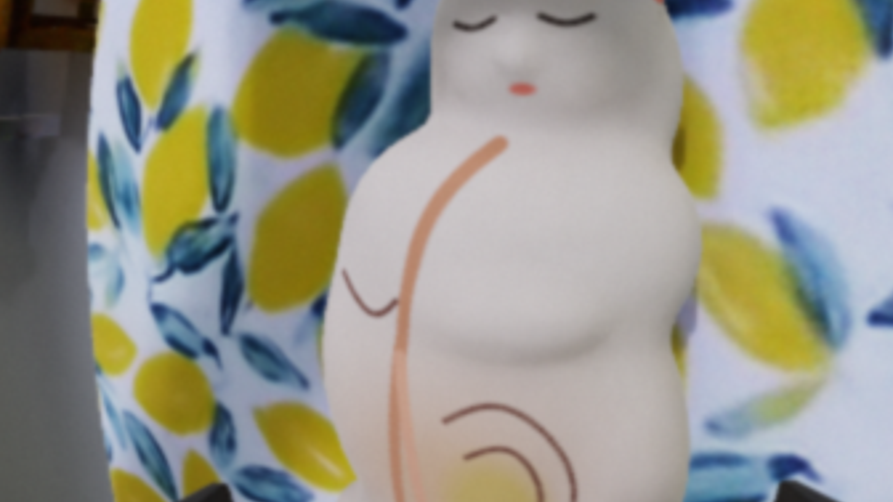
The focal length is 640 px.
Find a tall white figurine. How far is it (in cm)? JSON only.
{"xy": [506, 243], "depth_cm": 12.3}
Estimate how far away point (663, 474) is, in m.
0.132
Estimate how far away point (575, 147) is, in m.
0.126
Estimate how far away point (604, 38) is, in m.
0.117
